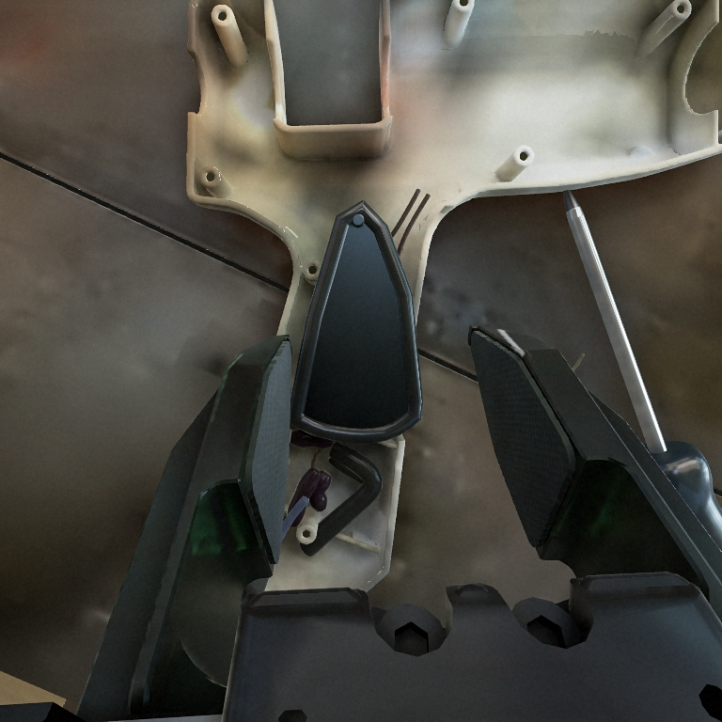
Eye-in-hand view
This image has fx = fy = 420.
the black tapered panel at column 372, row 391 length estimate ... 5.5 centimetres
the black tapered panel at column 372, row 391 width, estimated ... 2.8 centimetres
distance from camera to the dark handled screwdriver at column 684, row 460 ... 11.3 centimetres
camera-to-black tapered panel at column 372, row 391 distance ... 10.9 centimetres
